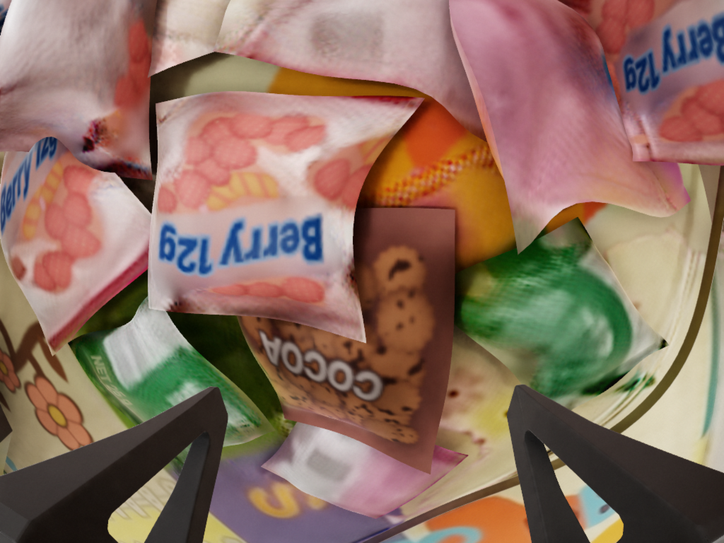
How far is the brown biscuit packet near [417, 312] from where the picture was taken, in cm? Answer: It's 12.3 centimetres away.
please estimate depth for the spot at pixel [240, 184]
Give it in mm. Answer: 107 millimetres, roughly.
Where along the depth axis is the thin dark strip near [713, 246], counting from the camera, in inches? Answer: I'd say 4.0 inches.
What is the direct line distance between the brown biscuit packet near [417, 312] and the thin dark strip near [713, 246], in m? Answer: 0.136 metres or so.
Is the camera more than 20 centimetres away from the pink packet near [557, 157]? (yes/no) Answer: no
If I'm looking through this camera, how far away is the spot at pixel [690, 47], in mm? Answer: That's 62 millimetres.
